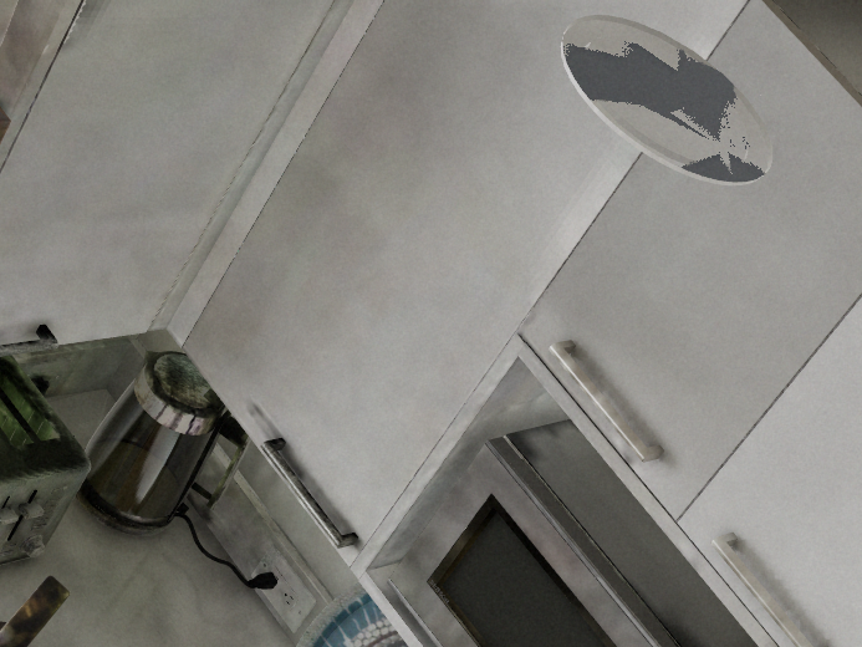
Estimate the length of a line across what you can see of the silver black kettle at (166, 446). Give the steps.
Actual span ≈ 20.6 cm
Opposite edges: (109, 410), (227, 486)
Span in pixels = √((227 − 109)² + (486 − 410)²) = 140 px
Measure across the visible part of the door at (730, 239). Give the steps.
Actual span ≈ 46.9 cm
Opposite edges: (586, 412), (856, 89)
Span in pixels = √((856 − 586)² + (412 − 89)²) = 421 px
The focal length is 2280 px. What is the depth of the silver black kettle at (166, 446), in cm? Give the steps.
Distance from the camera = focal length × actual span / span in pixels = 2280 × 20.6 / 140 = 335.5 cm
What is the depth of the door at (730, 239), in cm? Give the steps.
Distance from the camera = focal length × actual span / span in pixels = 2280 × 46.9 / 421 = 254.0 cm
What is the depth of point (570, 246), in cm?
254.2
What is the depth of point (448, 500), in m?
2.74
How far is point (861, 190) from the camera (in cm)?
229.0
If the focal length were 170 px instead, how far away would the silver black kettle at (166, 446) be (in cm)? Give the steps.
Distance from the camera = focal length × actual span / span in pixels = 170 × 20.6 / 140 = 25.0 cm
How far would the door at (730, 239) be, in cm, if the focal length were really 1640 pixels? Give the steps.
Distance from the camera = focal length × actual span / span in pixels = 1640 × 46.9 / 421 = 182.7 cm
